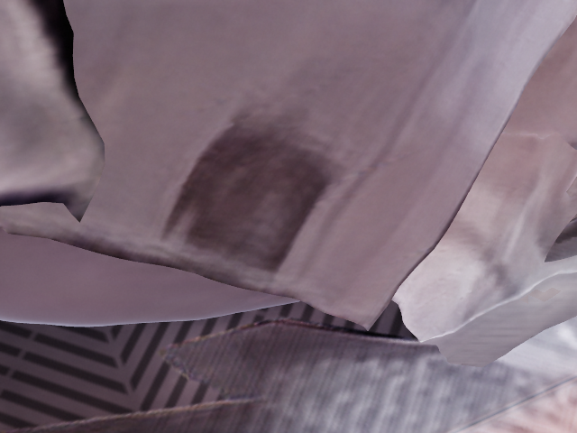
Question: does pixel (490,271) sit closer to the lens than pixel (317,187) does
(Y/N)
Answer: N

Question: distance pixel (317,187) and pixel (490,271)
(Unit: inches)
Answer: 7.9 inches

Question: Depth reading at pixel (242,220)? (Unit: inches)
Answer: 14.5 inches

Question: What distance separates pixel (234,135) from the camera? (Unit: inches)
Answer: 13.2 inches

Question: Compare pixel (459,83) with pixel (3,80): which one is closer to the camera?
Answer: pixel (3,80)

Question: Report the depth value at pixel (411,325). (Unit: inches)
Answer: 21.1 inches

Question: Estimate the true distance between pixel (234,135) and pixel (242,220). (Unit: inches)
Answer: 1.8 inches

